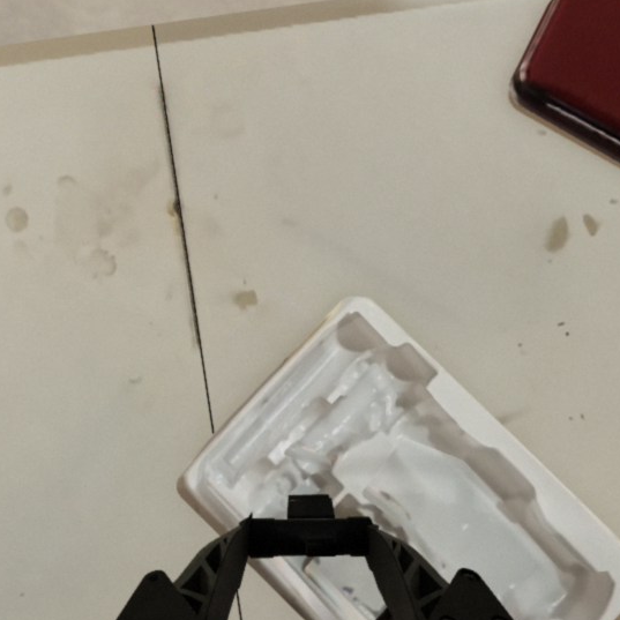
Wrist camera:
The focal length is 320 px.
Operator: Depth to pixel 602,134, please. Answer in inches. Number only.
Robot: 8.4
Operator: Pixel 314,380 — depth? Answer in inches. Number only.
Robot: 7.9
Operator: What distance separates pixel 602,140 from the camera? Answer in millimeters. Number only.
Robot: 216
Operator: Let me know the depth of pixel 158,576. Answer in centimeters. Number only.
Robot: 10.4
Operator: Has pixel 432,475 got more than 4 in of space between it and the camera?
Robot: Yes.
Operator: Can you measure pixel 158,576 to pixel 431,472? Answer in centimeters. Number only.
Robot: 16.2
